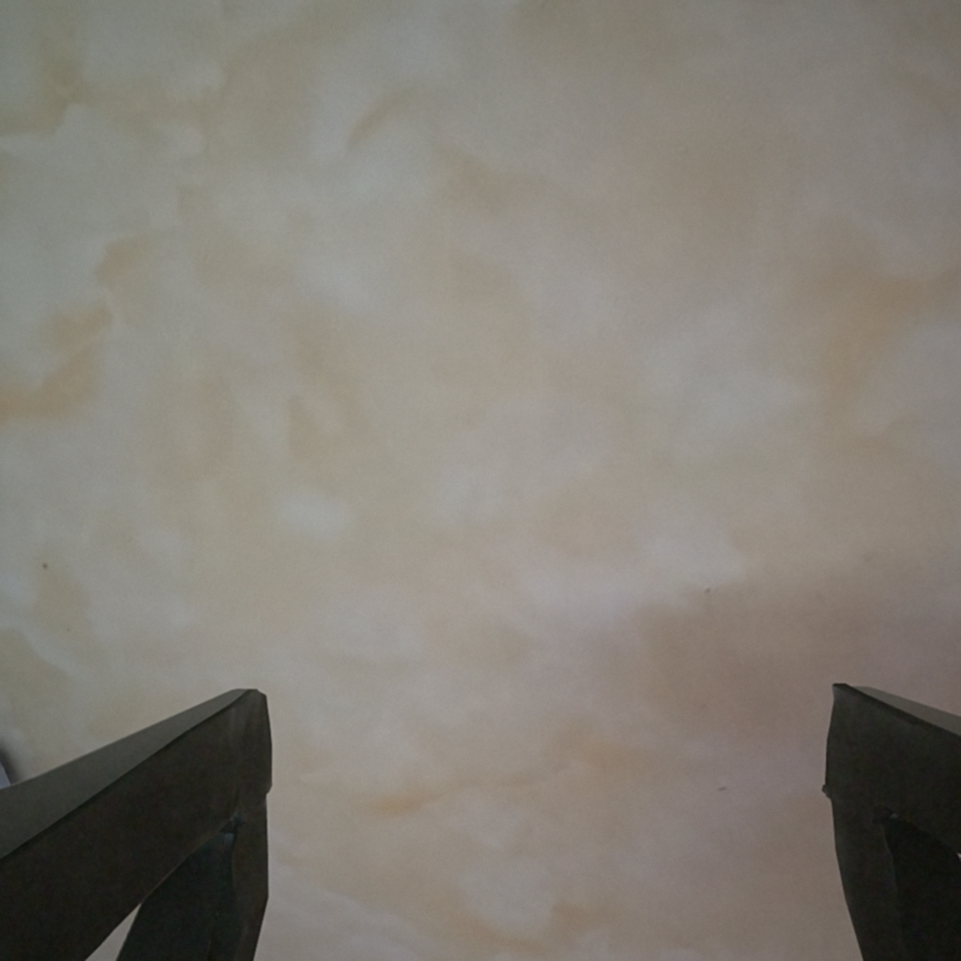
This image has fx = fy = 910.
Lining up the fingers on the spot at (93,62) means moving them 7.5 centimeters to the left and 7.6 centimeters up.
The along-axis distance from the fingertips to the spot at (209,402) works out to 10.0 centimeters.
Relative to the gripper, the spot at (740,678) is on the right.
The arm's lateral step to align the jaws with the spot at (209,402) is 6.3 centimeters to the left.
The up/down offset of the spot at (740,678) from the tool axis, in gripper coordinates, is 5.0 centimeters down.
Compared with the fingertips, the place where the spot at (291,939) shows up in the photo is lower.
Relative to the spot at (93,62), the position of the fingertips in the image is lower.
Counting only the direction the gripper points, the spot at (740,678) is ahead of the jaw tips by 9.7 centimeters.
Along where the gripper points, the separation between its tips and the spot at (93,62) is 9.2 centimeters.
